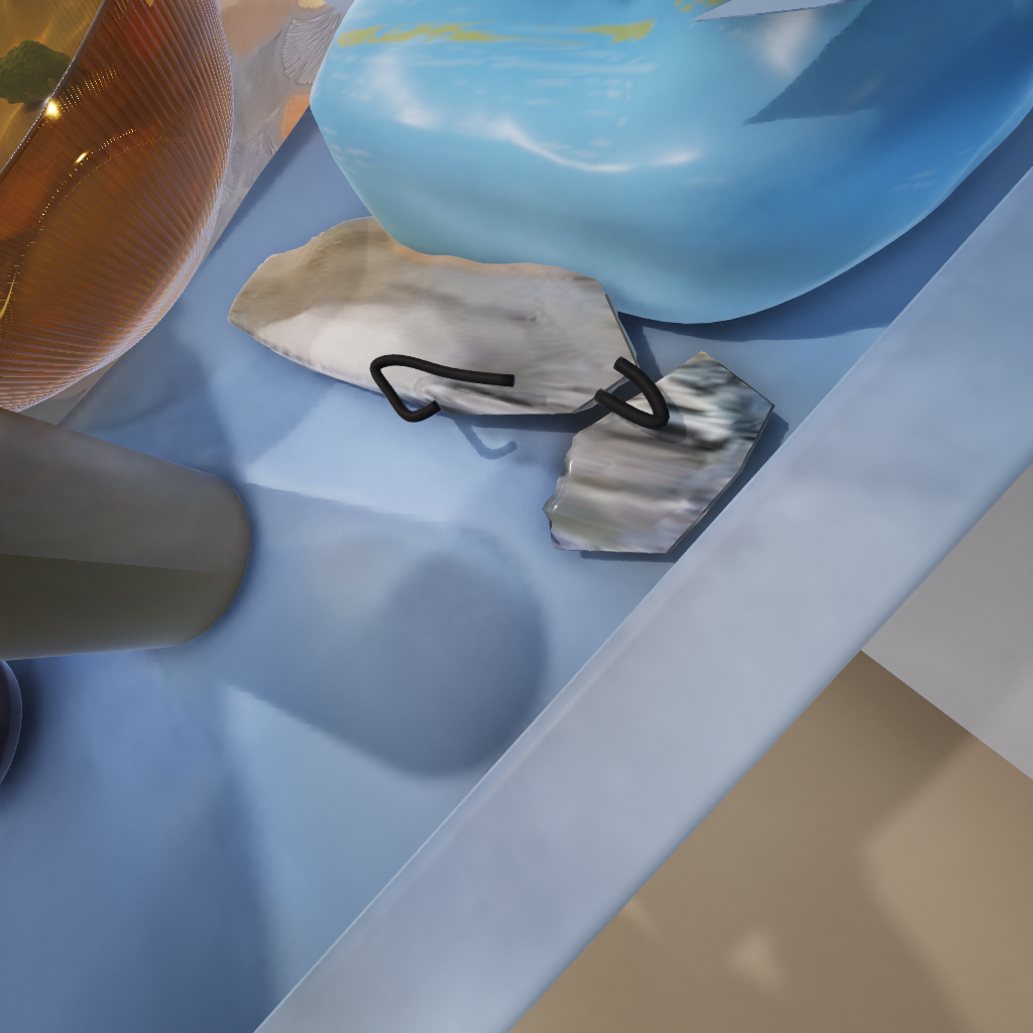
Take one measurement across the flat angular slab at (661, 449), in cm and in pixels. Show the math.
Physical size ~ 6.5 cm
Opposite edges: (575, 550), (730, 370)
Size in pixels = sqrt((730 - 575)**2 + (550 - 370)**2) = 238 px
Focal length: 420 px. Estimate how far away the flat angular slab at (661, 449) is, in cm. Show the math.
Distance from the camera = focal length * physical size / size in pixels = 420 * 6.5 / 238 = 11.5 cm
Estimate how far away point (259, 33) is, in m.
0.217
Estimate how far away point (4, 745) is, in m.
0.162
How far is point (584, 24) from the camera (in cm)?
9.7
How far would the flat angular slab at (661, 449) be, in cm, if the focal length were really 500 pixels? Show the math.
Distance from the camera = focal length * physical size / size in pixels = 500 * 6.5 / 238 = 13.7 cm
